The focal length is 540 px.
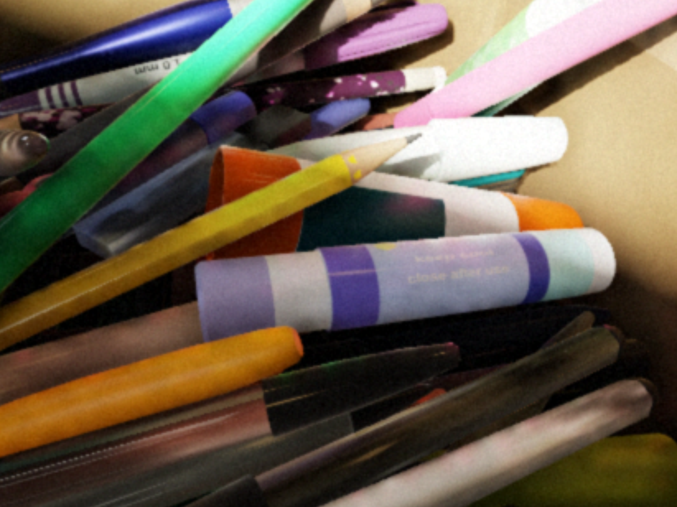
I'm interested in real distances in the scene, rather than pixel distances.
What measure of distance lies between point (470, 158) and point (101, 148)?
0.09 meters

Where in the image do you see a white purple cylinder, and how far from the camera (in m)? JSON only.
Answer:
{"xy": [401, 272], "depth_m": 0.111}

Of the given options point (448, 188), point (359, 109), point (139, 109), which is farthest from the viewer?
point (359, 109)

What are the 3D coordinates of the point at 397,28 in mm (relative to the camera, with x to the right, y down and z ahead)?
(20, -71, 174)

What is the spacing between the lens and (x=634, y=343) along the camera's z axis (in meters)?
0.12

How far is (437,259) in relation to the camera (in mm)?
115

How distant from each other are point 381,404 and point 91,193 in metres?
0.07

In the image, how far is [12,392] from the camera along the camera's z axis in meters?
0.10

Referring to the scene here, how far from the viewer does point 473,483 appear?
0.08m

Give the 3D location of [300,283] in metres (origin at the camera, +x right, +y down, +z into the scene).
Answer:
(-0.007, 0.006, 0.105)

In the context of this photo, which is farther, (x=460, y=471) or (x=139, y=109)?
(x=139, y=109)

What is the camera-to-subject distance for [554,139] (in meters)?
0.15

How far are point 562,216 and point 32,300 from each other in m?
0.13

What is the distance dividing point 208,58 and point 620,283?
121mm

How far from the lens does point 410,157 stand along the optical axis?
0.15 m

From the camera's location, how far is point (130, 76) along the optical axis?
0.523 ft

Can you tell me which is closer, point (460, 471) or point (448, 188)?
point (460, 471)

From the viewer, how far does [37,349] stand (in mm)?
107
